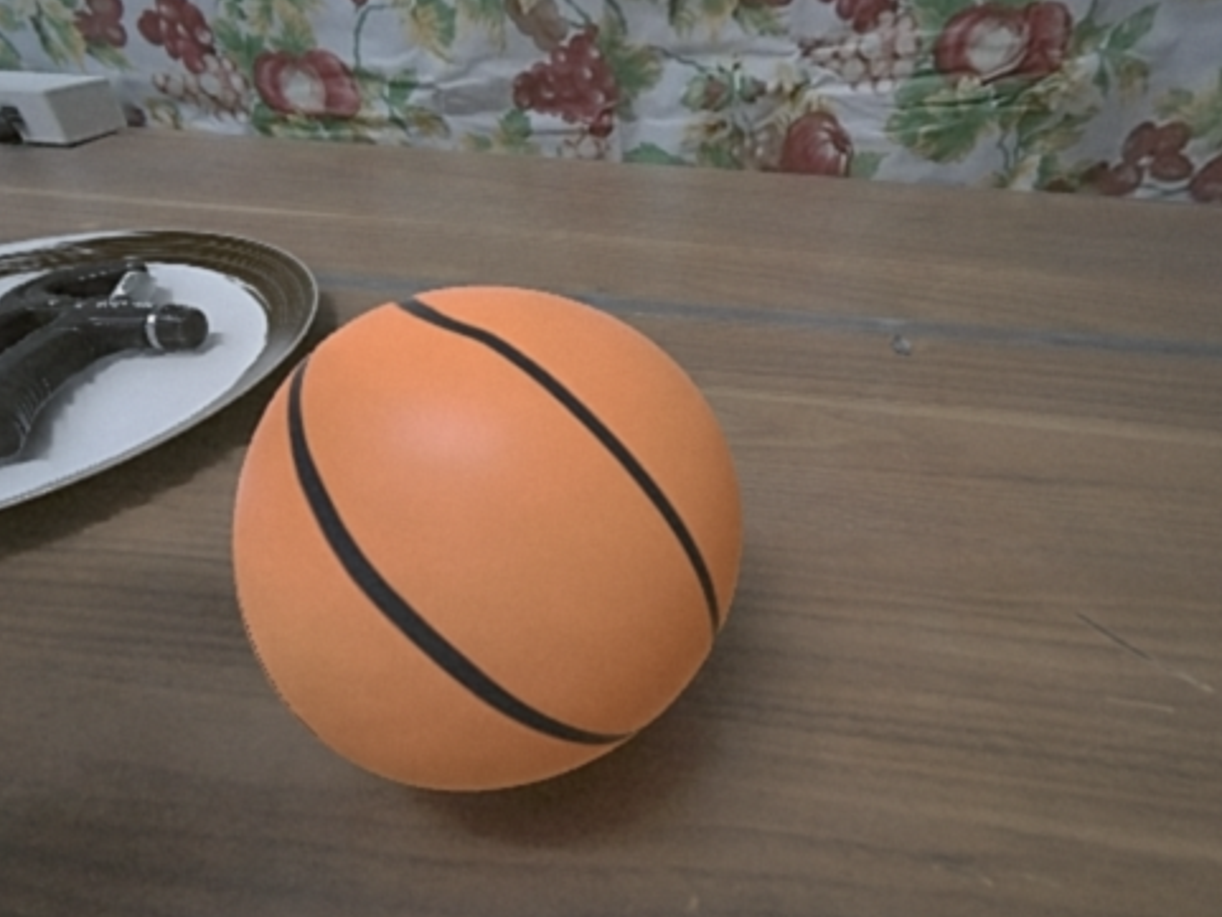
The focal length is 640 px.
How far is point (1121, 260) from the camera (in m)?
0.441
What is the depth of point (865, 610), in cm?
21.0
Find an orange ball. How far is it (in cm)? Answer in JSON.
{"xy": [458, 539], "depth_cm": 10.0}
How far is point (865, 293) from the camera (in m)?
0.390
